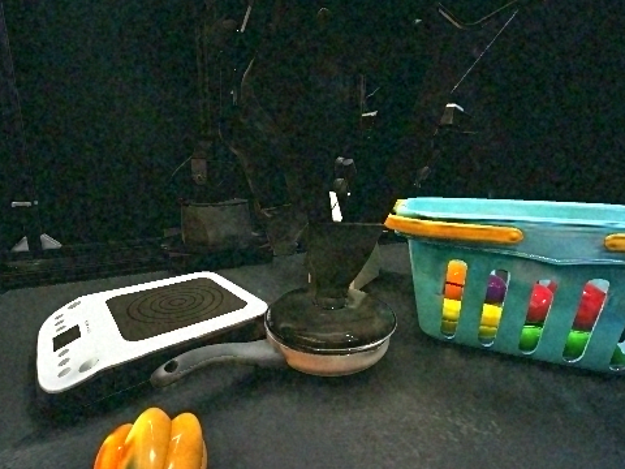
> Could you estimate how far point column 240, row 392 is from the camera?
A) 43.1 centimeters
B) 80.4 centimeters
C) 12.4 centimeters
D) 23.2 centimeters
D
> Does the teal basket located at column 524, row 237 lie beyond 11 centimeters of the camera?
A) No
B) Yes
B
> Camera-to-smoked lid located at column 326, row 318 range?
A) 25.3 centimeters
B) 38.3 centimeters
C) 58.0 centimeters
A
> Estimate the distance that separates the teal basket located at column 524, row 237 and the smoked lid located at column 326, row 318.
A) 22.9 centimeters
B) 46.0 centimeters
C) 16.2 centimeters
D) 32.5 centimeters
C
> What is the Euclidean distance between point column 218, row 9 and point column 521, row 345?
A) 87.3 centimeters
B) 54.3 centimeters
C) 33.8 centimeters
C
